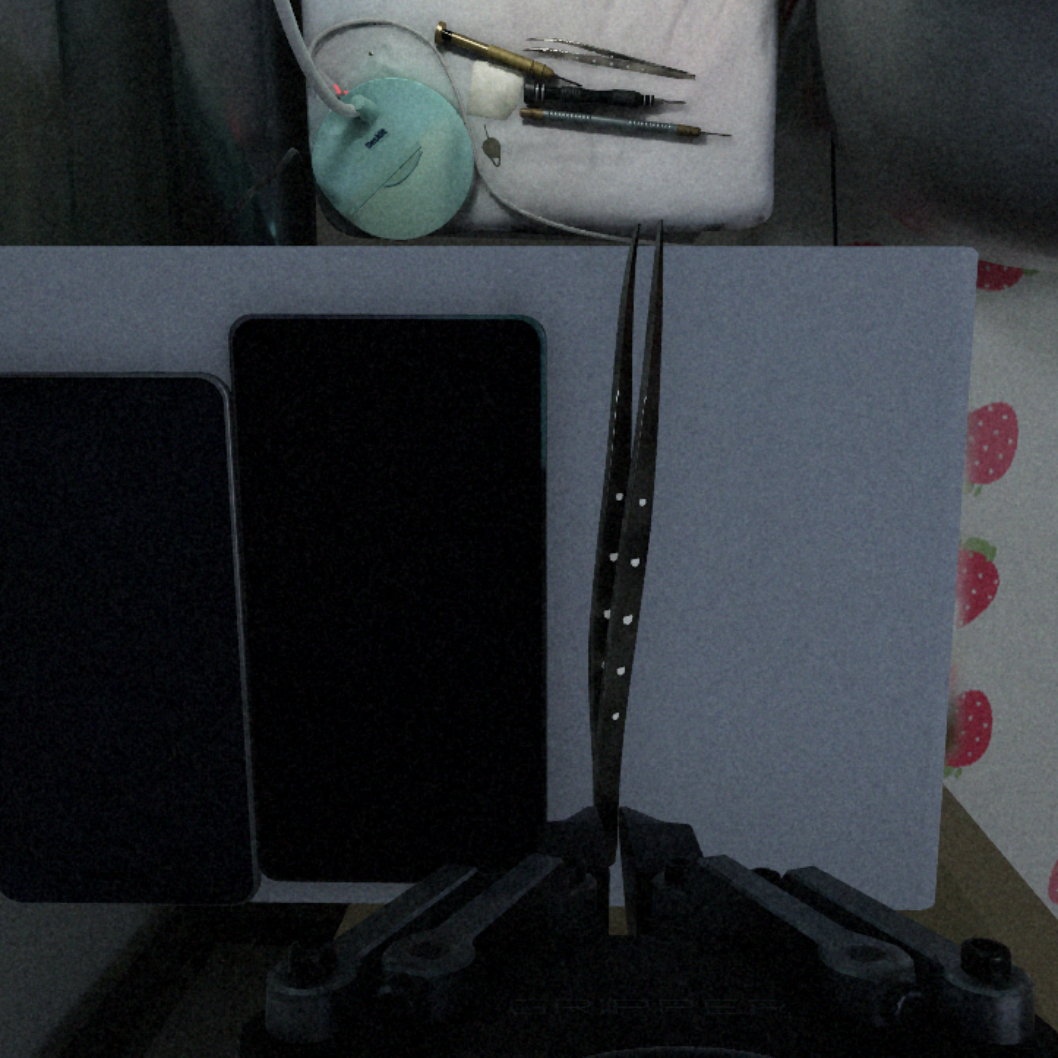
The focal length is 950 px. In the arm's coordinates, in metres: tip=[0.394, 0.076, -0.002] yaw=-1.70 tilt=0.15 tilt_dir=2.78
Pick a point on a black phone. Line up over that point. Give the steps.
Black phone: pixel (425, 464)
Going straight down, the gripper lands at: (604, 734)
Gap right in the picture ~ -0.049 m
Gap up in the picture ~ 0.078 m
Picture right, in the arm's axes = (cos(yaw), sin(yaw)) = (cos(-1.70), sin(-1.70)) = (-0.129, -0.992)
Picture up, in the arm's axes = (-sin(yaw), cos(yaw)) = (0.992, -0.129)
Move = gap right * picture right + gap up * picture up = -0.049 * (-0.129, -0.992) + 0.078 * (0.992, -0.129) = (0.084, 0.039) m
Goal = tip + move = (0.394, 0.076) + (0.084, 0.039) = (0.478, 0.115) m
Length of the move = sqrt(0.084**2 + 0.039**2) = 0.093 m
Lined up to begin with (within 0.02 m)? 0.093 >= 0.02, so no
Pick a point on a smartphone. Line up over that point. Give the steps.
Smartphone: pixel (95, 687)
Going straight down, the gripper lands at: (604, 734)
Gap right in the picture ~ -0.141 m
Gap up in the picture ~ 0.015 m
Picture right, in the arm's axes = (cos(yaw), sin(yaw)) = (cos(-1.70), sin(-1.70)) = (-0.129, -0.992)
Picture up, in the arm's axes = (-sin(yaw), cos(yaw)) = (0.992, -0.129)
Move = gap right * picture right + gap up * picture up = -0.141 * (-0.129, -0.992) + 0.015 * (0.992, -0.129) = (0.033, 0.138) m
Goal = tip + move = (0.394, 0.076) + (0.033, 0.138) = (0.427, 0.214) m
Length of the move = sqrt(0.033**2 + 0.138**2) = 0.142 m
Lined up to begin with (within 0.02 m)? 0.142 >= 0.02, so no
